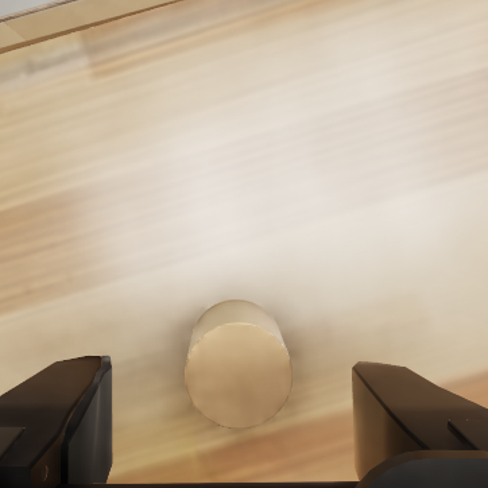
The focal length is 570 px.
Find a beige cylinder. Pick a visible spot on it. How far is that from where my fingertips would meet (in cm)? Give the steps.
Where the fingertips would meet: pixel (231, 407), depth ≈ 12.2 cm
Beige cylinder: pixel (221, 361), depth ≈ 14.5 cm
Ahead = object depth − fingertip depth = 14.5 − 12.2 = 2.3 cm
Right of the fingertips ≈ -0.2 cm
Down from the fingertips ≈ -0.4 cm
Distance = √(ahead² + right² + down²) = √(2.3² + (-0.2)² + (-0.4)²) = 2.3 cm
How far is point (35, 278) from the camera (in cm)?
17.5
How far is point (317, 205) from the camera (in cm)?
17.4
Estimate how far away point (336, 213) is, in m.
0.17
